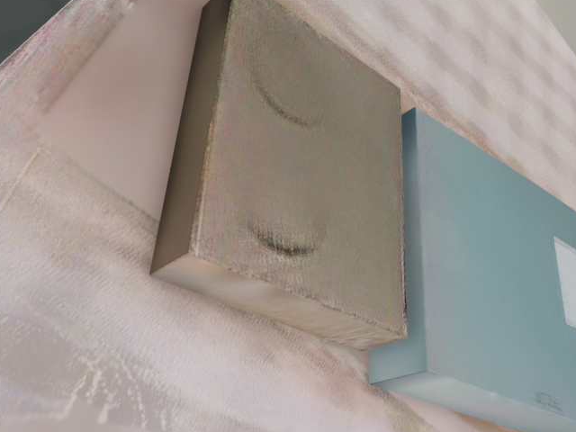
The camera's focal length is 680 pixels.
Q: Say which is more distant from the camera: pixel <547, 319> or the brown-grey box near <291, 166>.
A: Pixel <547, 319>.
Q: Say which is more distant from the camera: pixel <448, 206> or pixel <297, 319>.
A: Pixel <448, 206>.
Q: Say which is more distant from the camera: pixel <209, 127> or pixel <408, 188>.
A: Pixel <408, 188>.
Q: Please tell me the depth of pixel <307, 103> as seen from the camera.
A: 0.520 m.
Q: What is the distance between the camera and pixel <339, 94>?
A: 0.551 m.
